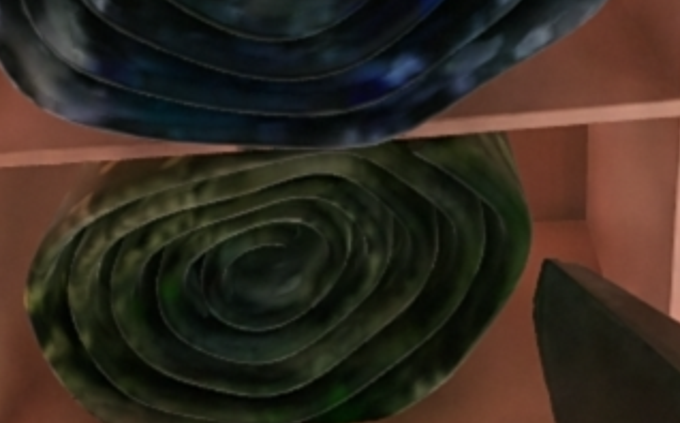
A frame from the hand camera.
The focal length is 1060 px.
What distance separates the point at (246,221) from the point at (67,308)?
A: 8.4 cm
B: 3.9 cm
B: 3.9 cm
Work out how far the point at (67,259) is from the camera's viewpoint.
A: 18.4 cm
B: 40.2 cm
A: 18.4 cm
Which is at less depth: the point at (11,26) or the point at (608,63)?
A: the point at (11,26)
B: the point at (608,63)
A: the point at (11,26)
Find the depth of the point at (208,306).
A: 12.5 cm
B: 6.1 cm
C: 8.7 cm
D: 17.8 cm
D: 17.8 cm
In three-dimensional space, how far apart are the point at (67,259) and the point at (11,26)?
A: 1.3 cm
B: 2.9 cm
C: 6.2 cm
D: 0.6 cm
C: 6.2 cm
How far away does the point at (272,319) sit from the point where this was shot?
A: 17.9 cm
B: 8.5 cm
A: 17.9 cm
